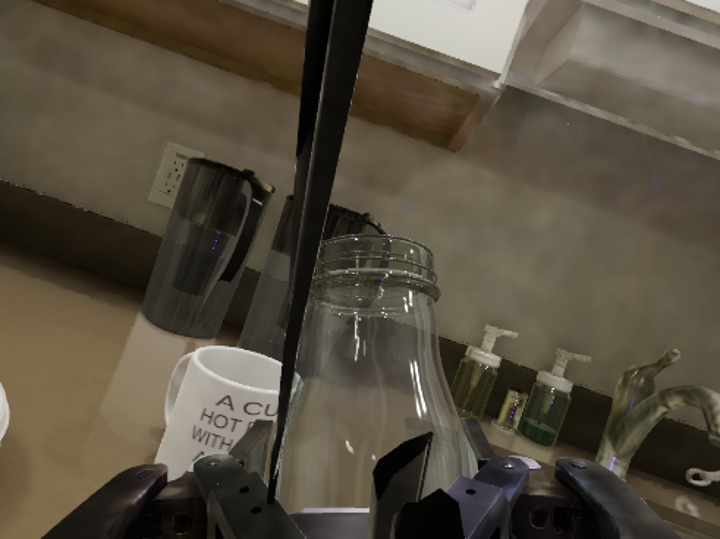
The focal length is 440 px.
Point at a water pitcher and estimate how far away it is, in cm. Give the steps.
Position in the image: (203, 232)
Endpoints: (181, 335), (233, 168)
Apparent size = √((233 − 181)² + (335 − 168)²) = 175 px
True size ≈ 25.4 cm
Distance from the camera = focal length × true size / apparent size = 440 × 25.4 / 175 = 63.9 cm
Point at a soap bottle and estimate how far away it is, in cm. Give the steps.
Position in the image: (477, 366)
Endpoints: (460, 362), (495, 378)
Apparent size = √((495 − 460)² + (378 − 362)²) = 38 px
True size ≈ 6.2 cm
Distance from the camera = focal length × true size / apparent size = 440 × 6.2 / 38 = 71.8 cm
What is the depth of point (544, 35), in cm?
66.2
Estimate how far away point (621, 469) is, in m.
0.69
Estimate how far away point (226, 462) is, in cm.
13.3
